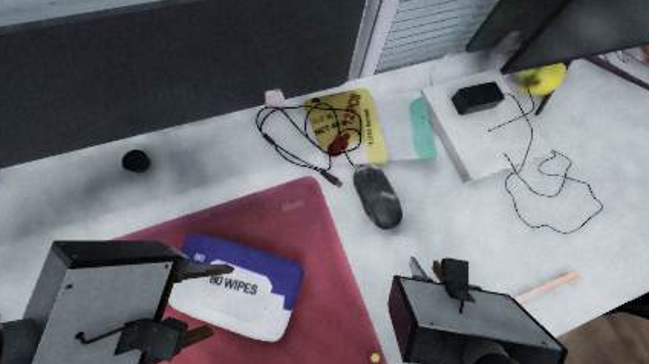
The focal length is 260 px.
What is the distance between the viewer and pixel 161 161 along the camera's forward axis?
50.4cm

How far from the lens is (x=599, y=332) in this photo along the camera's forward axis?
1.188 meters

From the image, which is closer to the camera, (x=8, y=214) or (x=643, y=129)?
(x=8, y=214)

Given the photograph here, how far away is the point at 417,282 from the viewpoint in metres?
0.319

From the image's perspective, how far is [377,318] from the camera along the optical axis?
0.450 metres

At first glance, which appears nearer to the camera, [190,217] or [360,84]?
[190,217]

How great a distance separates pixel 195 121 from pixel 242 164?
0.130m

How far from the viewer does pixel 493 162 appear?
0.522 meters

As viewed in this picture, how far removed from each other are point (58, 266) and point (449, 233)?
0.533 metres

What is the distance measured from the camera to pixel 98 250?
214 mm

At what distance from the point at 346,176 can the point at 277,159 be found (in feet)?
0.466

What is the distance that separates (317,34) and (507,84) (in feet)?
1.575

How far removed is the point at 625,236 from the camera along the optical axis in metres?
0.528

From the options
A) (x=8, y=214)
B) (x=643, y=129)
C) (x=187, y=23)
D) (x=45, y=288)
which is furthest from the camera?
(x=643, y=129)

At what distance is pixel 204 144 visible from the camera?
521mm

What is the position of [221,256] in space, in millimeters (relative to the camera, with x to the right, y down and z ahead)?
(-167, 118, 422)

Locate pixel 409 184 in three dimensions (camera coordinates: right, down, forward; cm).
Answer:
(17.0, 0.3, 52.8)

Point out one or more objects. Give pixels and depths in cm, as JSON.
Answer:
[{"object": "snack bag", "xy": [365, 109], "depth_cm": 54.5}, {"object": "flat white box", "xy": [467, 130], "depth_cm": 54.1}, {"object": "dark grey computer mouse", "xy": [375, 204], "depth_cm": 47.5}, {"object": "dark grey desk divider", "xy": [156, 45], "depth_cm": 34.2}]
